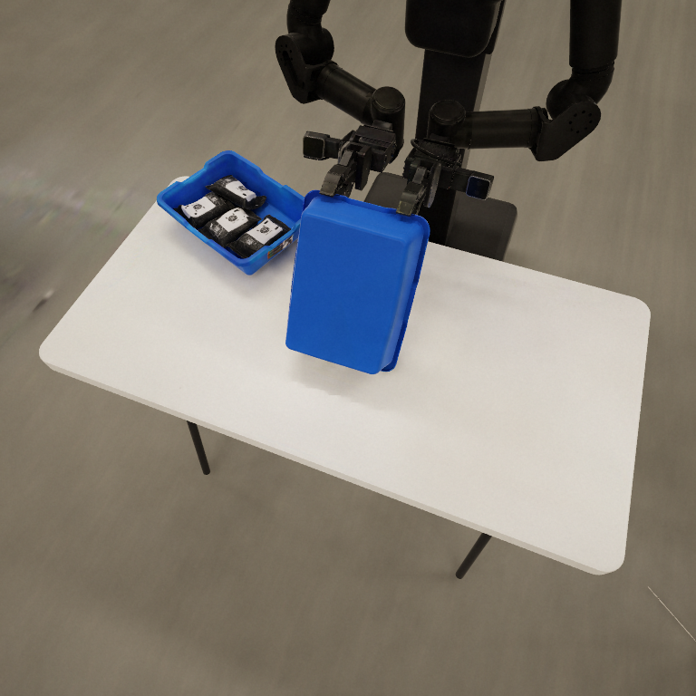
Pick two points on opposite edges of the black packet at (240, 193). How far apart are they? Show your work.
Real span ≈ 12.1 cm
Edges: (217, 181), (261, 205)
Span in pixels = √((261 - 217)² + (205 - 181)²) = 50 px
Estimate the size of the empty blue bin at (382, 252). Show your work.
Real span ≈ 29.8 cm
Edges: (330, 362), (370, 204)
Span in pixels = √((370 - 330)² + (362 - 204)²) = 163 px
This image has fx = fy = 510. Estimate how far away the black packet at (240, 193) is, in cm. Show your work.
Distance = focal length · real span / span in pixels = 510 · 12.1 / 50 = 123.4 cm
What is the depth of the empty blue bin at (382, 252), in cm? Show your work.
Distance = focal length · real span / span in pixels = 510 · 29.8 / 163 = 93.2 cm
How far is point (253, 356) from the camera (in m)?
1.064
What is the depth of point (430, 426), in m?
0.980
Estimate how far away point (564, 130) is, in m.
1.015
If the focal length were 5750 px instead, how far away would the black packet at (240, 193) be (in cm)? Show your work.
Distance = focal length · real span / span in pixels = 5750 · 12.1 / 50 = 1391.5 cm
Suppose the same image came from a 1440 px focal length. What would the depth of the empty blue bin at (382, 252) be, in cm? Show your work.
Distance = focal length · real span / span in pixels = 1440 · 29.8 / 163 = 263.3 cm
